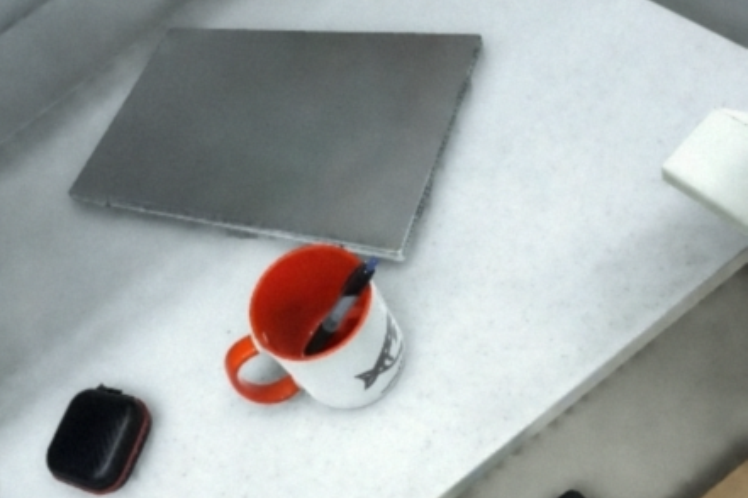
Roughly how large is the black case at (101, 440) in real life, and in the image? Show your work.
True size ≈ 6.8 cm
Opposite edges: (60, 421), (138, 457)
Apparent size = √((138 - 60)² + (457 - 421)²) = 86 px
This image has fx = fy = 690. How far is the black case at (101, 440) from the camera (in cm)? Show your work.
Depth = focal length × true size / apparent size = 690 × 6.8 / 86 = 54.6 cm
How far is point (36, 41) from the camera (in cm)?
75.9
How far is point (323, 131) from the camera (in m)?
0.616
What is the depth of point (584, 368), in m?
0.457
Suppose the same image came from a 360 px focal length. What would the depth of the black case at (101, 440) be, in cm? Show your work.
Depth = focal length × true size / apparent size = 360 × 6.8 / 86 = 28.5 cm
